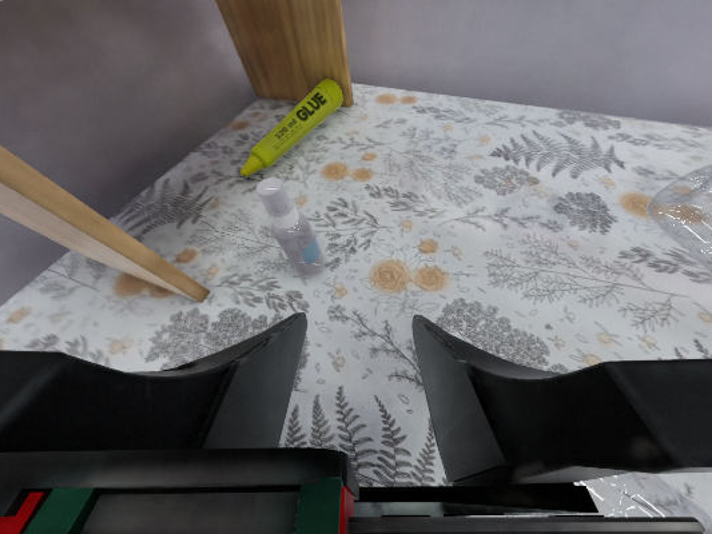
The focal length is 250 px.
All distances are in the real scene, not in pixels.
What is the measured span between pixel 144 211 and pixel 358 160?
0.296 m

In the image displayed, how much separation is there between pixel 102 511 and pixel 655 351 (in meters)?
0.309

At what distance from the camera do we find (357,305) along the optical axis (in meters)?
0.237

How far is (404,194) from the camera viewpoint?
1.005ft

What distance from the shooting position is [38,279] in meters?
0.306

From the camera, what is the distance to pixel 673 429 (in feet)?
0.091

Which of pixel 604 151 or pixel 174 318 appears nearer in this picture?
pixel 174 318

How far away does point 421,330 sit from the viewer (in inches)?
4.91

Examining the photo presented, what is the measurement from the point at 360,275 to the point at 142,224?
0.296 meters

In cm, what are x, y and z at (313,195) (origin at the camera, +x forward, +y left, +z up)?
(32.5, 5.3, 9.3)

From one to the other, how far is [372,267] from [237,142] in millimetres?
330

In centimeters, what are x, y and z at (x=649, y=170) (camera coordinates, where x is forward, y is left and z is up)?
(27.8, -35.5, 11.7)

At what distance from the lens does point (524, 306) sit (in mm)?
215

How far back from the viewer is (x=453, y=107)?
0.395m

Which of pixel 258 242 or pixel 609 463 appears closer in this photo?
pixel 609 463

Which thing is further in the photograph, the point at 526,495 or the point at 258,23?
the point at 258,23

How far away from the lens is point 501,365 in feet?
0.239
